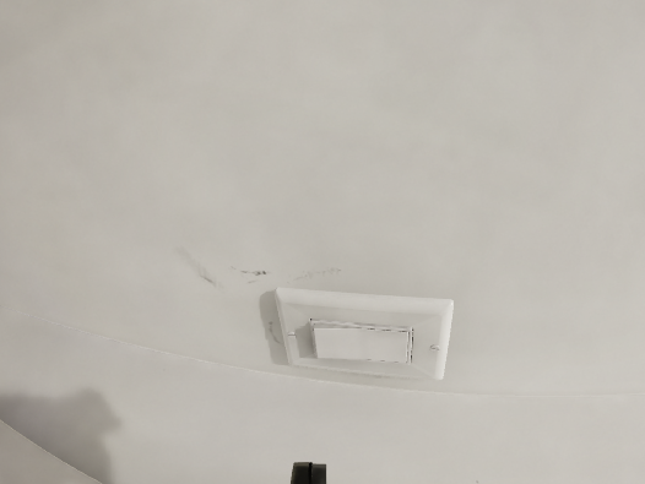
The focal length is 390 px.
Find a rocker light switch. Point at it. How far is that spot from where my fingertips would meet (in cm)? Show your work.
Where the fingertips would meet: at (309, 483), depth ≈ 12.8 cm
Rocker light switch: at (362, 347), depth ≈ 25.1 cm
Forward = object depth - fingertip depth = 25.1 - 12.8 = 12.3 cm
Right of the fingertips ≈ 3.2 cm
Down from the fingertips ≈ -2.2 cm
Total distance = √(forward² + right² + down²) = √(12.3² + 3.2² + (-2.2)²) = 12.9 cm
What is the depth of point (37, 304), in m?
0.378
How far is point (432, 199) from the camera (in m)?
0.198
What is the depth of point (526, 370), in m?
0.238
